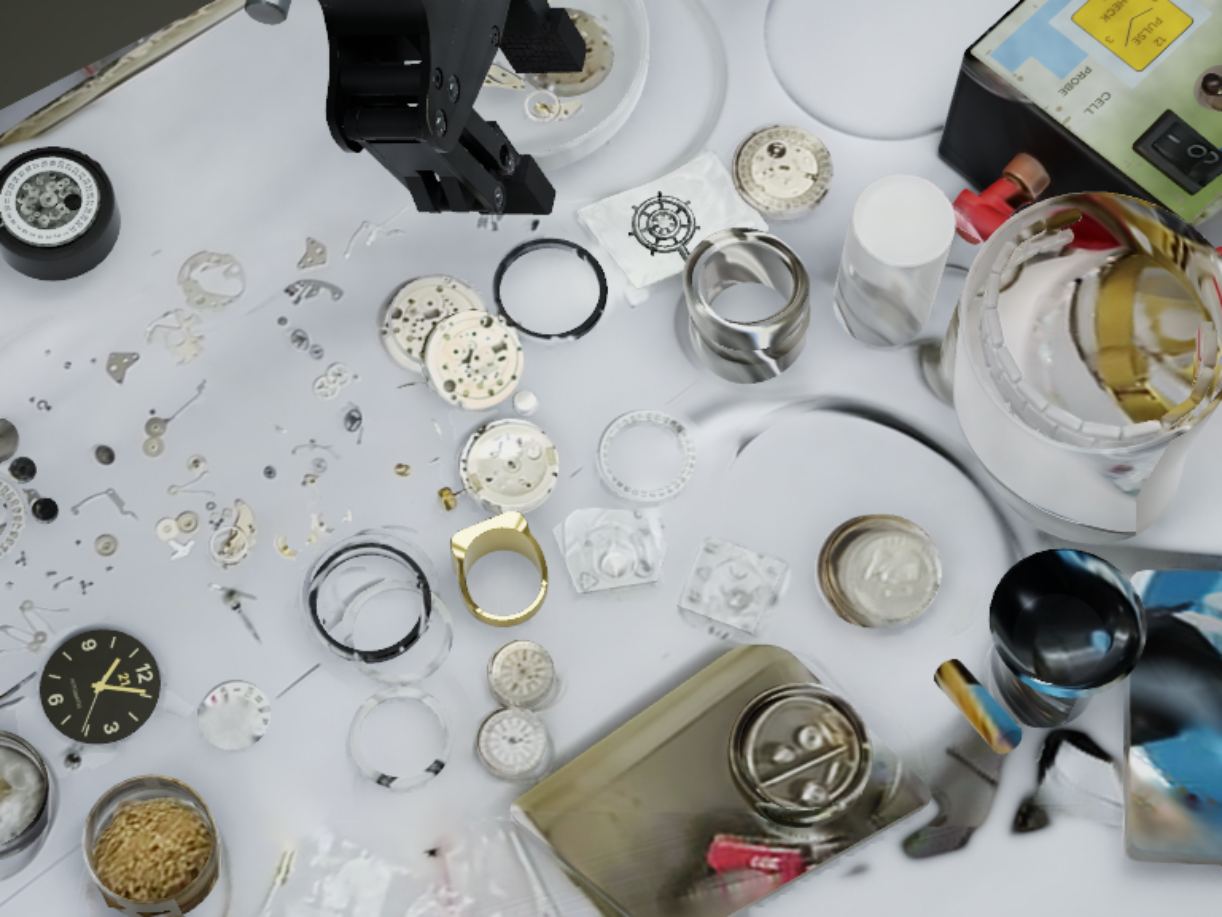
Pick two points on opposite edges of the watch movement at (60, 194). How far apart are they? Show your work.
Actual size ≈ 3.5 cm
Endpoints: (60, 146), (60, 279)
Size in pixels = 279 − 146 = 133 px
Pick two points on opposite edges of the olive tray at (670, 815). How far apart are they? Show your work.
Actual size ≈ 7.7 cm
Endpoints: (596, 889), (855, 709)
Size in pixels = √((855 − 596)² + (889 − 709)²) = 315 px
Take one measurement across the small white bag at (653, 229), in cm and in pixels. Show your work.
Actual size ≈ 3.9 cm
Endpoints: (606, 251), (737, 192)
Size in pixels = √((737 − 606)² + (251 − 192)²) = 144 px
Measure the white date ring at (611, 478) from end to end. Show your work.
Actual size ≈ 2.6 cm
Endpoints: (595, 456), (695, 456)
Size in pixels = 695 − 595 = 100 px
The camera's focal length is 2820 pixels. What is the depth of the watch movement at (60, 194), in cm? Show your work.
Distance = focal length × actual size / size in pixels = 2820 × 3.5 / 133 = 74.2 cm
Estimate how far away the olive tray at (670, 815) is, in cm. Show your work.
Distance = focal length × actual size / size in pixels = 2820 × 7.7 / 315 = 68.9 cm
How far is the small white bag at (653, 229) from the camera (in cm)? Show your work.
Distance = focal length × actual size / size in pixels = 2820 × 3.9 / 144 = 76.4 cm
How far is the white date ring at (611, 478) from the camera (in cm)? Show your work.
Distance = focal length × actual size / size in pixels = 2820 × 2.6 / 100 = 73.3 cm
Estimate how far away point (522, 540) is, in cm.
70.3
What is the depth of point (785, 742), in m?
0.686
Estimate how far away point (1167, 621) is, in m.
0.703
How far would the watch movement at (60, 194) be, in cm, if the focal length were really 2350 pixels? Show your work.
Distance = focal length × actual size / size in pixels = 2350 × 3.5 / 133 = 61.8 cm
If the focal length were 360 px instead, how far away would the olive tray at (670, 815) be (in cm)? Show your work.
Distance = focal length × actual size / size in pixels = 360 × 7.7 / 315 = 8.8 cm
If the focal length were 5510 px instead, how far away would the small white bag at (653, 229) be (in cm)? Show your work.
Distance = focal length × actual size / size in pixels = 5510 × 3.9 / 144 = 149.2 cm
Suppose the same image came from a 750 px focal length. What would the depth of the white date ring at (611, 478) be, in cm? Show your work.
Distance = focal length × actual size / size in pixels = 750 × 2.6 / 100 = 19.5 cm
